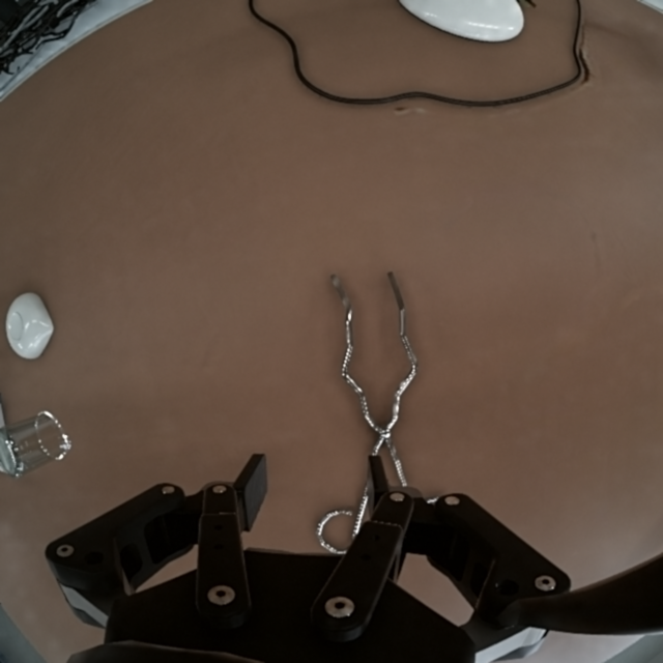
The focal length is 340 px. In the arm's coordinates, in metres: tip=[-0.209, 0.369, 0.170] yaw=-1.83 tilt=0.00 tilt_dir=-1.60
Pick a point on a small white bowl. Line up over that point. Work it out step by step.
Small white bowl: at (26, 339)
Spot straight below the gripper: (326, 416)
Offset right in the picture ≈ -0.292 m
Offset up in the picture ≈ 0.054 m
Picture right, in the arm's axes = (cos(yaw), sin(yaw)) = (cos(-1.83), sin(-1.83)) = (-0.256, -0.967)
Picture up, in the arm's axes = (-sin(yaw), cos(yaw)) = (0.967, -0.256)
Move = offset right × picture right + offset up × picture up = -0.292 × (-0.256, -0.967) + 0.054 × (0.967, -0.256) = (0.127, 0.269) m
Goal = tip + move = (-0.209, 0.369) + (0.127, 0.269) = (-0.082, 0.638) m
Distance to move = √(0.127² + 0.269²) = 0.297 m
Already lined up (within 0.02 m)? 0.297 ≥ 0.02, so no
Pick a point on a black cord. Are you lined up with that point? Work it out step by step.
Black cord: at (484, 104)
Spot straight below the gripper: (326, 416)
Offset right in the picture ≈ 0.134 m
Offset up in the picture ≈ 0.261 m
Picture right, in the arm's axes = (cos(yaw), sin(yaw)) = (cos(-1.83), sin(-1.83)) = (-0.256, -0.967)
Picture up, in the arm's axes = (-sin(yaw), cos(yaw)) = (0.967, -0.256)
Move = offset right × picture right + offset up × picture up = 0.134 × (-0.256, -0.967) + 0.261 × (0.967, -0.256) = (0.218, -0.196) m
Goal = tip + move = (-0.209, 0.369) + (0.218, -0.196) = (0.009, 0.173) m
Distance to move = √(0.218² + (-0.196)²) = 0.293 m
Lined up (within 0.02 m)? 0.293 ≥ 0.02, so no
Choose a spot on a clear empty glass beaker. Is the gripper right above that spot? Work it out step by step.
Clear empty glass beaker: at (24, 436)
Spot straight below the gripper: (326, 416)
Offset right in the picture ≈ -0.274 m
Offset up in the picture ≈ -0.032 m
Picture right, in the arm's axes = (cos(yaw), sin(yaw)) = (cos(-1.83), sin(-1.83)) = (-0.256, -0.967)
Picture up, in the arm's axes = (-sin(yaw), cos(yaw)) = (0.967, -0.256)
Move = offset right × picture right + offset up × picture up = -0.274 × (-0.256, -0.967) + (-0.032) × (0.967, -0.256) = (0.039, 0.273) m
Goal = tip + move = (-0.209, 0.369) + (0.039, 0.273) = (-0.170, 0.642) m
Distance to move = √(0.039² + 0.273²) = 0.276 m
Lined up (within 0.02 m)? 0.276 ≥ 0.02, so no
